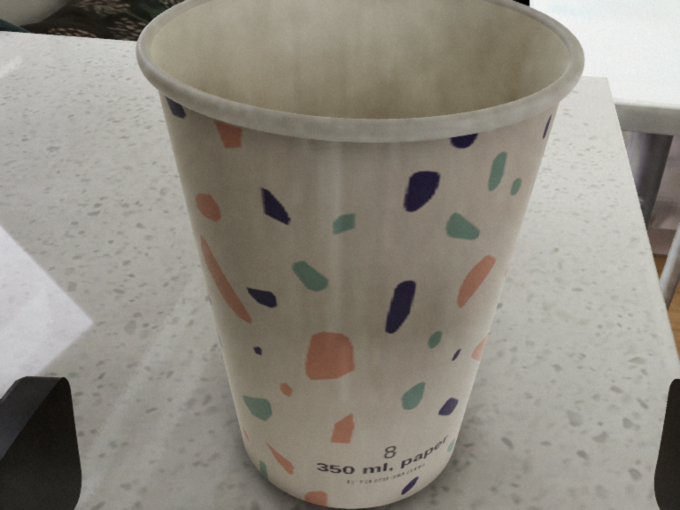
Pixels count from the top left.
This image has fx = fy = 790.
From the camera's point of view, which is nearer: the speckled paper cup seen at <406, 212> or pixel <89, 118>?
A. the speckled paper cup seen at <406, 212>
B. pixel <89, 118>

A

how far away is pixel <520, 354> from the camera in this shot
A. 19 inches
B. 10 inches

B

From where the camera sits, does pixel <168, 3> lie nearer than pixel <375, 52>?
A. No
B. Yes

A

